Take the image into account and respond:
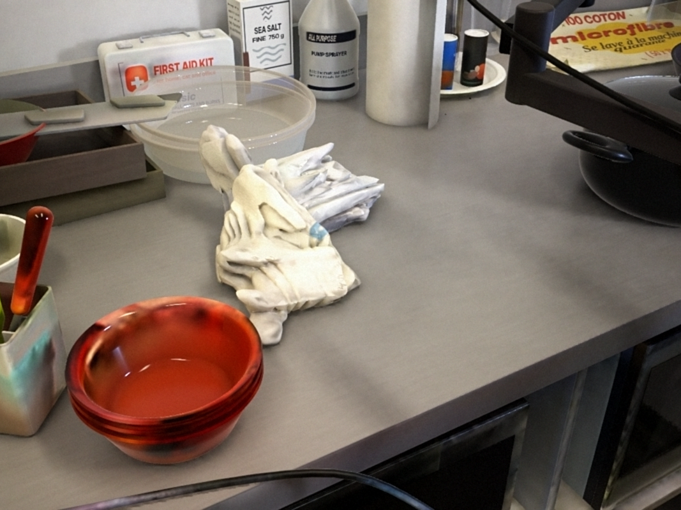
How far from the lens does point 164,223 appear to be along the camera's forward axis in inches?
36.77

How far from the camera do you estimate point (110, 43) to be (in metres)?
1.135

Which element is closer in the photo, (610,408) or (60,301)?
(60,301)

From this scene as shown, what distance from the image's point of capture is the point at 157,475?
0.600 metres

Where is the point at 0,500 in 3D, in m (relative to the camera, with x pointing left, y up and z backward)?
(0.260, -0.188, -0.577)

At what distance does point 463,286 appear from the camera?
2.703 ft

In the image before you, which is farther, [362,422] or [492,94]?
[492,94]

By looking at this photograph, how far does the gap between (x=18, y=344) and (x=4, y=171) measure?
0.328 meters

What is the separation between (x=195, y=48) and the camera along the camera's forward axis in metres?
1.152

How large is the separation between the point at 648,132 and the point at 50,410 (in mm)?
524

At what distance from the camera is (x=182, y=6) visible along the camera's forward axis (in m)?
1.204

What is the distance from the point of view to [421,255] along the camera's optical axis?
0.876 metres

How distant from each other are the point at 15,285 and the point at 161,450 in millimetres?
171

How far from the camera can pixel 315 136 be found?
1.157 metres

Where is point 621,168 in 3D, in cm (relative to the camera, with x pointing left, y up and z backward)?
(-33.3, 10.3, -91.4)

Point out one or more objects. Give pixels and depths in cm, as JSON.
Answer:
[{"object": "white paper towel roll", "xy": [390, 43], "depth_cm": 112.9}, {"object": "crumpled cream towel", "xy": [254, 257], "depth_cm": 77.6}, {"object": "red bowl", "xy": [166, 352], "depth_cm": 68.0}]

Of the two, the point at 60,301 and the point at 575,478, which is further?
the point at 575,478

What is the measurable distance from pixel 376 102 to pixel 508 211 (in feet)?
1.101
